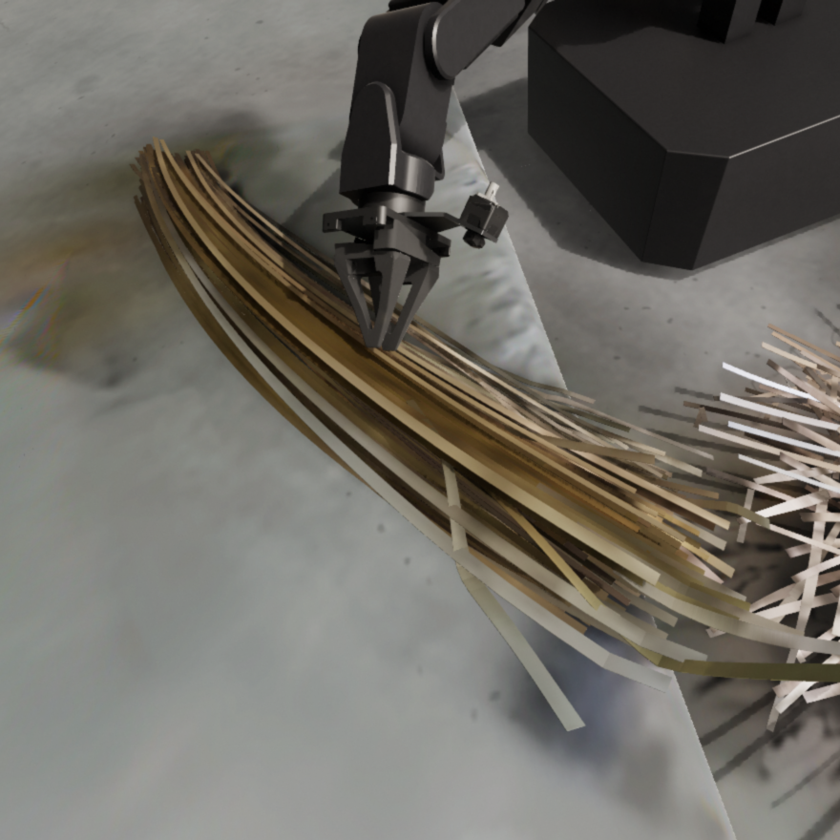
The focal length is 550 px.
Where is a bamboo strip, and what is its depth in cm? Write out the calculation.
Position in the image: (512, 438)
Edges: (372, 352), (684, 541)
Size in the image = √((684 - 372)² + (541 - 352)²) = 365 px
Real size ≈ 28.8 cm
Depth = focal length · real size / size in the image = 550 · 28.8 / 365 = 43.4 cm
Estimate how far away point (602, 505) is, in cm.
40.4
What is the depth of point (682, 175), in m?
0.848
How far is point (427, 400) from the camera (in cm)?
46.0
